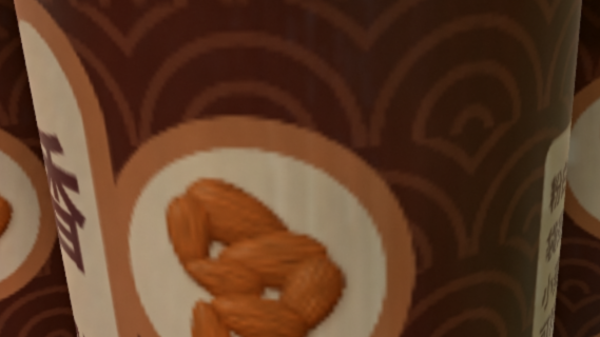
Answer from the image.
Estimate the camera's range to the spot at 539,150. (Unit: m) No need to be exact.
It's 0.07 m away.
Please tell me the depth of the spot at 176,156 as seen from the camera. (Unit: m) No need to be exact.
Roughly 0.06 m from the viewpoint.
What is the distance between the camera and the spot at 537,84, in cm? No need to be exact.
I'd say 7 cm.
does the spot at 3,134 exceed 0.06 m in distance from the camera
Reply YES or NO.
YES.
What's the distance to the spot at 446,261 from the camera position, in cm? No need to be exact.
Maybe 7 cm.
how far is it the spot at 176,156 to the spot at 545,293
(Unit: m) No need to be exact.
0.05 m or so.
